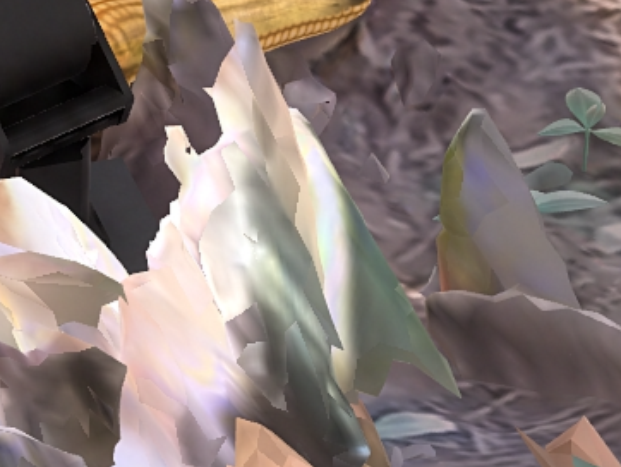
1. Am I right that the spot at <134, 299> is closer to the camera than the spot at <590, 114>, or not?
yes
2. Estimate, in the real 3D scene, the distance from the upright tapered plant stub near <464, 266> to the spot at <590, 114>. Reply in plain English.
Straight-line distance, the upright tapered plant stub near <464, 266> to the spot at <590, 114>: 0.5 feet.
3. Of the two, the spot at <42, 234> and the small green weed near <575, 100>, which is closest to the camera? Answer in a sentence.
Measured from the camera, the closer of the spot at <42, 234> and the small green weed near <575, 100> is the spot at <42, 234>.
4. Camera distance of the upright tapered plant stub near <464, 266>? Answer in a sentence.
The upright tapered plant stub near <464, 266> is at a depth of 9.3 feet.
5. What's the range from the camera to the spot at <69, 218>? Tell me briefly.
The depth of the spot at <69, 218> is 7.5 feet.
